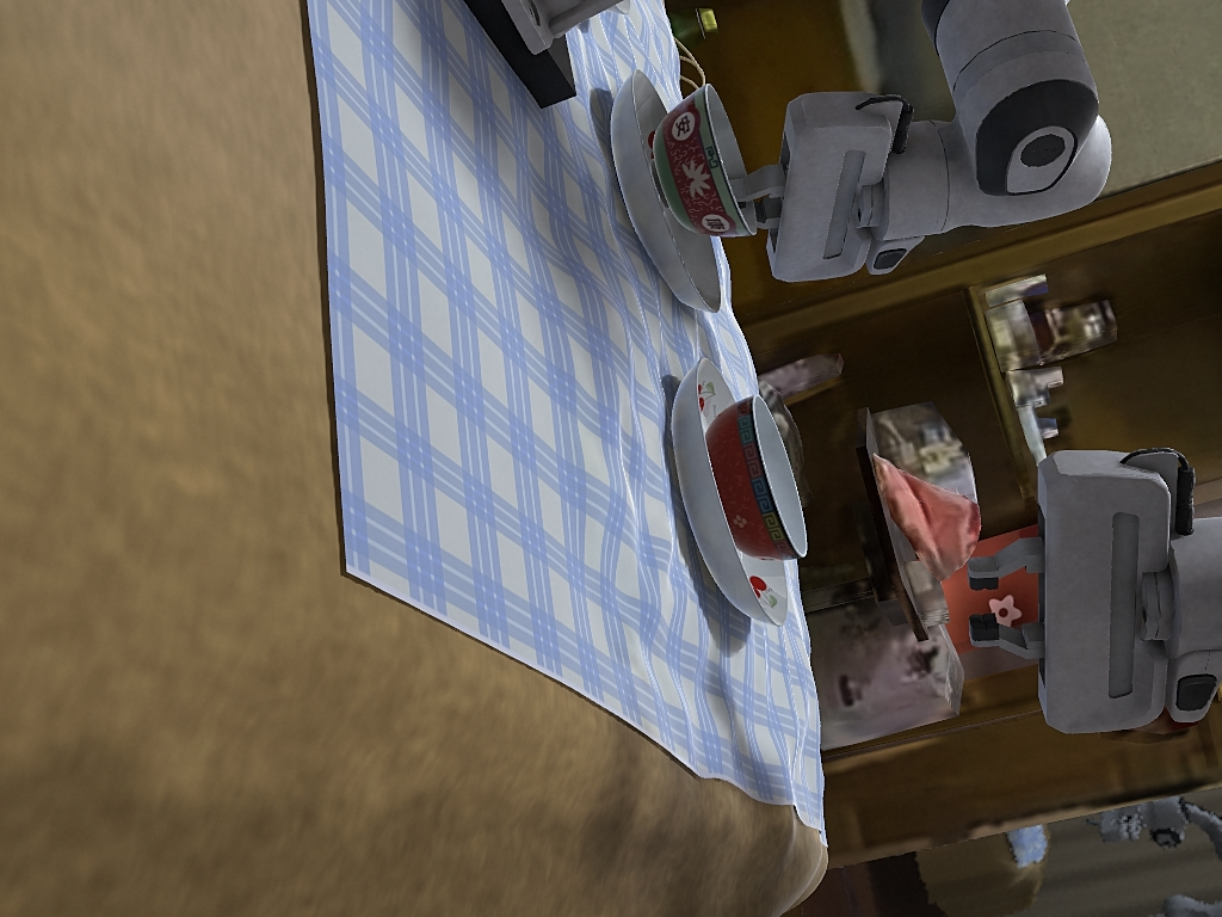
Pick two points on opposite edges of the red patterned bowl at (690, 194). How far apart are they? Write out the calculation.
Real size ≈ 10.0 cm
Edge pixels: (678, 103), (718, 236)
Size in the image = √((718 − 678)² + (236 − 103)²) = 139 px
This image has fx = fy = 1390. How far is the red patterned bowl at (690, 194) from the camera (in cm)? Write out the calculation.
Distance = focal length × real size / size in the image = 1390 × 10.0 / 139 = 100.0 cm
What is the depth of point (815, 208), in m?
1.077
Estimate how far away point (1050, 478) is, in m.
0.853
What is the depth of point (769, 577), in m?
1.003
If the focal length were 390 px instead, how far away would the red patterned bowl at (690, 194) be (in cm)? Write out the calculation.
Distance = focal length × real size / size in the image = 390 × 10.0 / 139 = 28.1 cm
